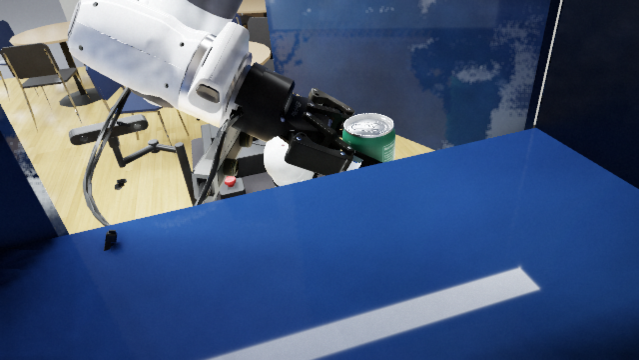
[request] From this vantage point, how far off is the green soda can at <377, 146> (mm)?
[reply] The green soda can at <377, 146> sits about 452mm away.
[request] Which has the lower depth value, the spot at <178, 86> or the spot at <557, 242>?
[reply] That's the spot at <557, 242>.
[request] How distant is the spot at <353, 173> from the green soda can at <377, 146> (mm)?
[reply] Approximately 82mm.
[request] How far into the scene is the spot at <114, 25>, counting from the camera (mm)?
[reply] I'd estimate 411mm.
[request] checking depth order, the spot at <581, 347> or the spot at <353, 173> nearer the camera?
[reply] The spot at <581, 347> is the nearer one.
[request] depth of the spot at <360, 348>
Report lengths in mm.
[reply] The depth is 236mm.
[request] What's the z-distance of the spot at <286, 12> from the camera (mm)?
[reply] About 665mm.
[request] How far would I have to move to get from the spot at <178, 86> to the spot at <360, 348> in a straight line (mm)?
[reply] It comes to 311mm.
